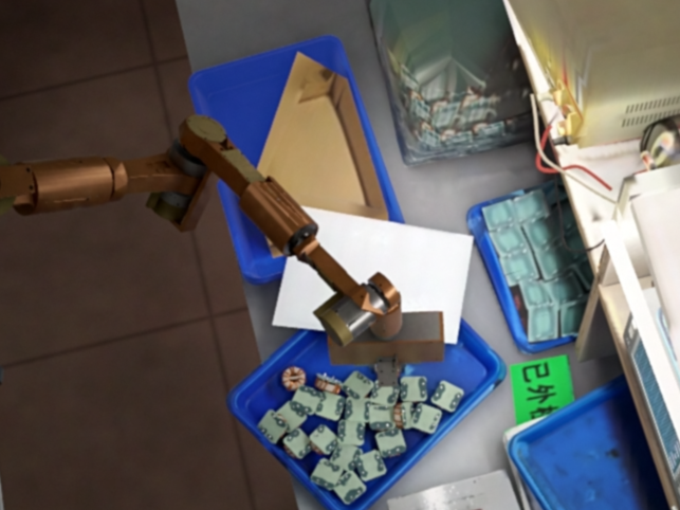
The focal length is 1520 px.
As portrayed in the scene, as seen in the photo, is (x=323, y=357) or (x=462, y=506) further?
(x=323, y=357)

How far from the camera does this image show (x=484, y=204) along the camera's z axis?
7.413 feet

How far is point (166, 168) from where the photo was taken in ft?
6.596

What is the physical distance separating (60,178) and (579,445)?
0.778m

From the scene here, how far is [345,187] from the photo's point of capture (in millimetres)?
2248

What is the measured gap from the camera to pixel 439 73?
2.275 meters

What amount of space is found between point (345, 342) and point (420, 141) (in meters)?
0.505

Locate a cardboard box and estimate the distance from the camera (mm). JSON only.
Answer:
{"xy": [328, 160], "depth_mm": 2266}

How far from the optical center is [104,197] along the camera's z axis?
1.926 m

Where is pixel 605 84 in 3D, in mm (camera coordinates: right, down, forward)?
(323, -208, 1846)

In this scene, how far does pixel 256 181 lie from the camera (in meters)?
1.957

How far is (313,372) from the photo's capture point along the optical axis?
2169mm

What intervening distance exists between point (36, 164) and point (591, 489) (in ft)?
2.768

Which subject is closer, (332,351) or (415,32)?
(332,351)

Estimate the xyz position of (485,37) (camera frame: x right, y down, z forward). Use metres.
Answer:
(0.220, -0.327, 2.291)

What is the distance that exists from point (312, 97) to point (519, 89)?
1.029 ft

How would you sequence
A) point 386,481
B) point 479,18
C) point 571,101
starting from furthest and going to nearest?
point 479,18, point 386,481, point 571,101

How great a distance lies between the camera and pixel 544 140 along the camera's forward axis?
1.977m
